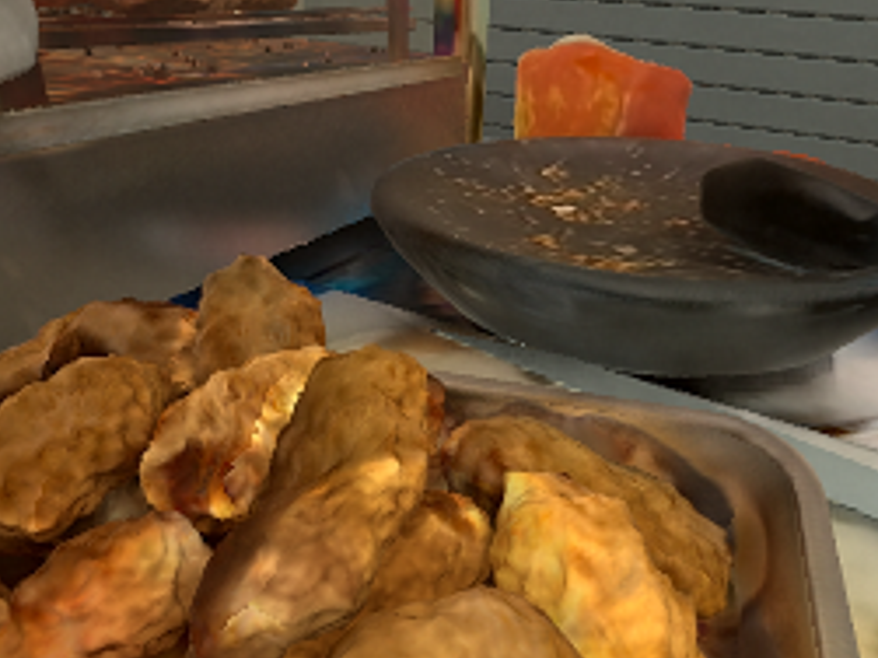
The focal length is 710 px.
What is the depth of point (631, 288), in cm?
31.0
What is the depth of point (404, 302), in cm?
47.7
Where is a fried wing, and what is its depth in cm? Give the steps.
Pixel: (40, 432)
Endpoints: (23, 389), (106, 492)
Size in pixels = sqrt((106 - 23)**2 + (492 - 389)**2) = 132 px
Real size ~ 3.4 cm
Depth = focal length * real size / size in pixels = 710 * 3.4 / 132 = 18.3 cm
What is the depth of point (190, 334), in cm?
25.0
